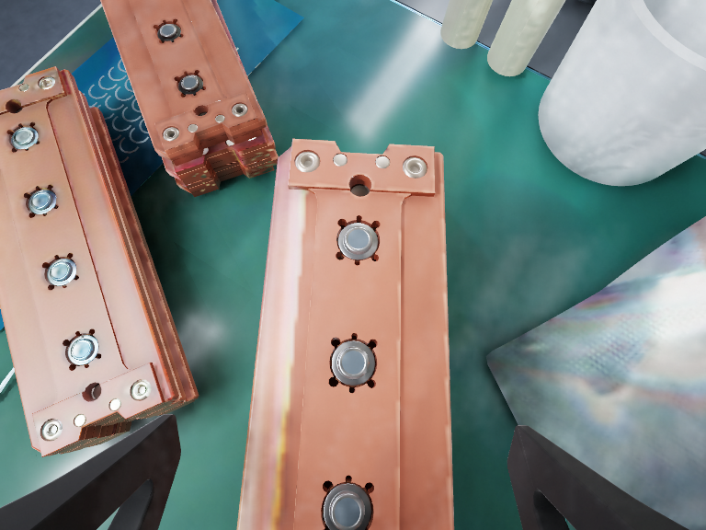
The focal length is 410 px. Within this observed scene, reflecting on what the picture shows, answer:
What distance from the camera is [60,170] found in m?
0.207

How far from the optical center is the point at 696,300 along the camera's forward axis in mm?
204

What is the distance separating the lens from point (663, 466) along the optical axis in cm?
19.2

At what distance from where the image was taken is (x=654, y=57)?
0.600 feet

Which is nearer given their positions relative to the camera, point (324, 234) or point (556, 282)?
point (324, 234)

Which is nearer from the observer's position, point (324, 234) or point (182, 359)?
point (324, 234)

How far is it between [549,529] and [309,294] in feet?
0.282

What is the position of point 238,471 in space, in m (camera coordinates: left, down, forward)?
(0.059, 0.106, 0.210)

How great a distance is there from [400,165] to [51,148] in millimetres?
187

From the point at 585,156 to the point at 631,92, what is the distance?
5.4 centimetres

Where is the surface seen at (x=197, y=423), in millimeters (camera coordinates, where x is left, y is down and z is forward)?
(83, 84, 216)

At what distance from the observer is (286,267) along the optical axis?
134 mm

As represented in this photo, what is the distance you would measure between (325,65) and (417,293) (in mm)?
221

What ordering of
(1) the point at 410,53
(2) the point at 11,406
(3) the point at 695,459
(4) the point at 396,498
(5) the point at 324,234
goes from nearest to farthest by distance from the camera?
1. (4) the point at 396,498
2. (5) the point at 324,234
3. (3) the point at 695,459
4. (2) the point at 11,406
5. (1) the point at 410,53

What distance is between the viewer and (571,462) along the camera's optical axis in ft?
0.277

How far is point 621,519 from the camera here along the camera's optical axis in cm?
6.6

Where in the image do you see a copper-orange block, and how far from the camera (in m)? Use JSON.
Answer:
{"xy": [191, 51], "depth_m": 0.232}

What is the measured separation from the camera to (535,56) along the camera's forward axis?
29.7cm
